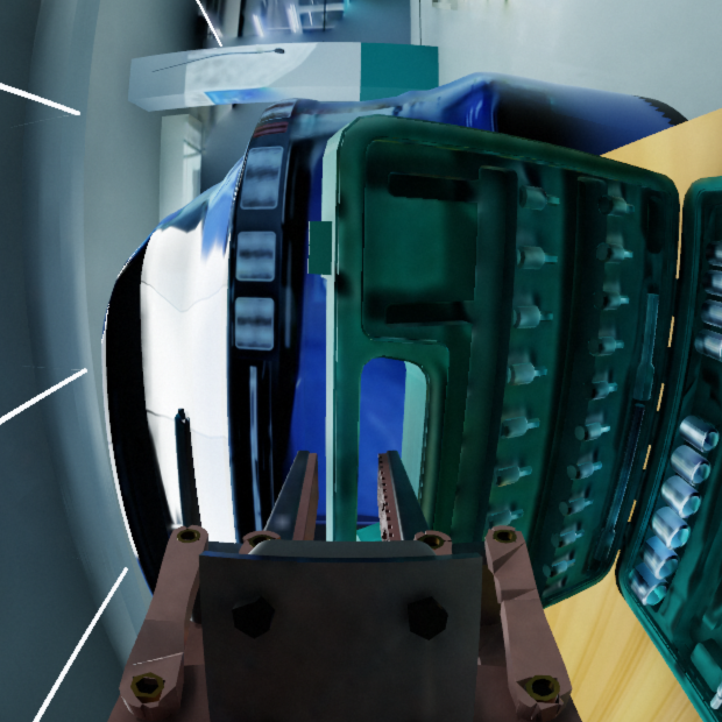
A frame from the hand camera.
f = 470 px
Now determine: the spot at pixel (x=522, y=642) or the spot at pixel (x=353, y=233), which is farther from the camera?
spot at pixel (x=353, y=233)
How far off is the spot at pixel (x=352, y=202) from whoever took this picture? Answer in millimeters. Just the number.
145
Tell me the distance from the viewpoint to the spot at pixel (x=380, y=147). Answer in millimeters. Just the number.
147
Check: the spot at pixel (x=559, y=536) nearer than 400 mm to camera?
Yes
ok so the spot at pixel (x=473, y=474) and the spot at pixel (x=431, y=170), which one is further away from the camera in this shot
spot at pixel (x=473, y=474)
How distant is the spot at pixel (x=353, y=233) from the spot at pixel (x=473, y=474)? Answer in millimeters. Just the number.
123
